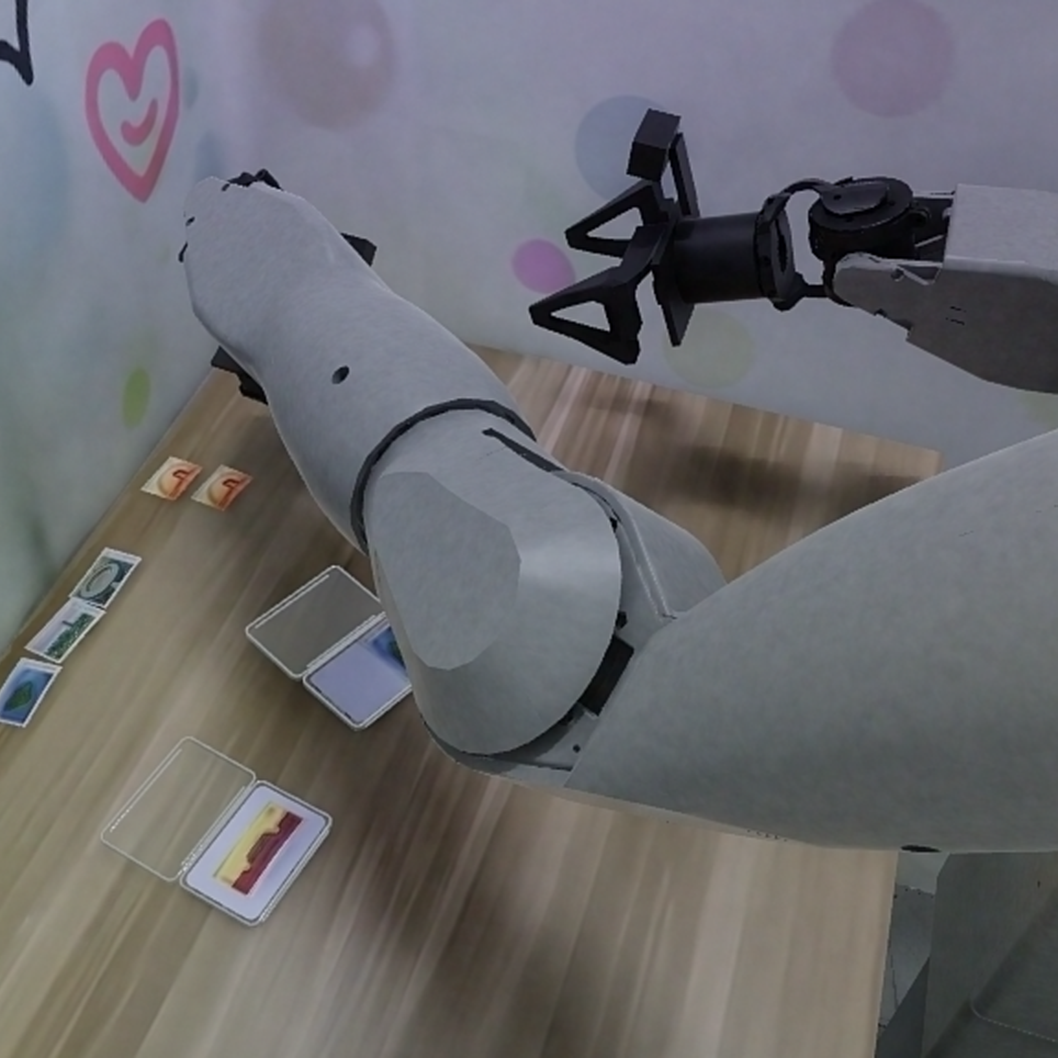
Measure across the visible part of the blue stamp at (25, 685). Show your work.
Actual size: about 4.9 cm
Opposite edges: (4, 721), (41, 661)
Apparent size = sqrt((41 - 4)^2 + (721 - 661)^2) = 70 px
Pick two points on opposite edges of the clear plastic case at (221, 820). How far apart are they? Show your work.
Actual size: about 8.4 cm
Opposite edges: (182, 888), (250, 770)
Apparent size = sqrt((250 - 182)^2 + (888 - 770)^2) = 136 px
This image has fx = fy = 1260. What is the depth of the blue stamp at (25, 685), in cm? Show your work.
Depth = focal length * actual size / apparent size = 1260 * 4.9 / 70 = 88.2 cm
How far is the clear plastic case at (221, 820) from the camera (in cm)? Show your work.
Depth = focal length * actual size / apparent size = 1260 * 8.4 / 136 = 77.8 cm
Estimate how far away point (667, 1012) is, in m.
0.693
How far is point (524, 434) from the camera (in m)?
0.565
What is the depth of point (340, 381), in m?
0.583
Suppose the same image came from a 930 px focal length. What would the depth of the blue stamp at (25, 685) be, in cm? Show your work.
Depth = focal length * actual size / apparent size = 930 * 4.9 / 70 = 65.1 cm
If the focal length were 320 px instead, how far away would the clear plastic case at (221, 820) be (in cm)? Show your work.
Depth = focal length * actual size / apparent size = 320 * 8.4 / 136 = 19.8 cm
